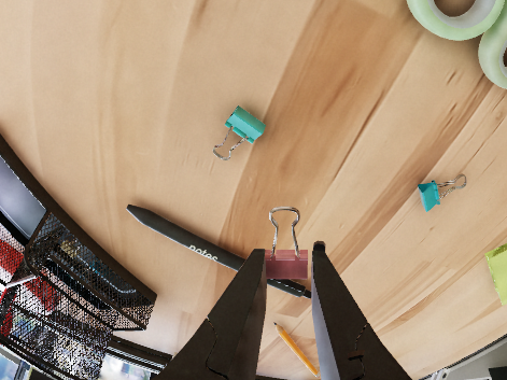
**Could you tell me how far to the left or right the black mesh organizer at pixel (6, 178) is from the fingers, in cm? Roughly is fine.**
Left 22 cm

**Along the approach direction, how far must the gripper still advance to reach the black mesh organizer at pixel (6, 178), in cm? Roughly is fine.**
Approximately 6 cm

